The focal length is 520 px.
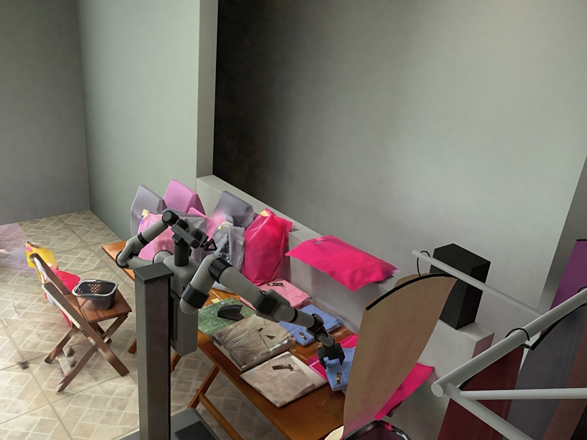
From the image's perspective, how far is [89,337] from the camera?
3.00 m

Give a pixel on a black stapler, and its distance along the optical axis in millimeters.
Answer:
(232,315), 2560 millimeters

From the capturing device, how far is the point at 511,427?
835 mm

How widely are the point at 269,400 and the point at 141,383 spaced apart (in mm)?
579

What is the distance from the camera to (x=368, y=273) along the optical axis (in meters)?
2.46

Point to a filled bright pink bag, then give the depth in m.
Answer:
[264,230], 2.826 m

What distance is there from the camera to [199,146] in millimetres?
3511

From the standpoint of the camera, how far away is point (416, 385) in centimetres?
221.4

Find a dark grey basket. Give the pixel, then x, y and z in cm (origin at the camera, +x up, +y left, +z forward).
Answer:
(91, 291), at (-43.8, 124.2, 319.7)

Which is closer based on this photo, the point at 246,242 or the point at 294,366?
the point at 294,366

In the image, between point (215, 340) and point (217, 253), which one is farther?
point (217, 253)

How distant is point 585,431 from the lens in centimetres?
299.5

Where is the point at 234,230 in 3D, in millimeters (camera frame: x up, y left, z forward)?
(-56, 321, 2837)

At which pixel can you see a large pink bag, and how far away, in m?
[351, 262], 2.541 m

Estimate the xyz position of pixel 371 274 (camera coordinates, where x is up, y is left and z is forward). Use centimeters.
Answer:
(-25.6, -36.9, 245.5)

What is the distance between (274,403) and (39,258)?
1.76 m

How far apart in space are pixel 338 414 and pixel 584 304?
106.5cm

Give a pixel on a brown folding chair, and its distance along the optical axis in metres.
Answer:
[59, 289], 3.168 metres

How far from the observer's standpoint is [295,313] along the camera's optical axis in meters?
2.03

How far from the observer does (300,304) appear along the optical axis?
8.938 ft

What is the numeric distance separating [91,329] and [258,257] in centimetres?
107.1

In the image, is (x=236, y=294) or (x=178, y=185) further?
(x=178, y=185)
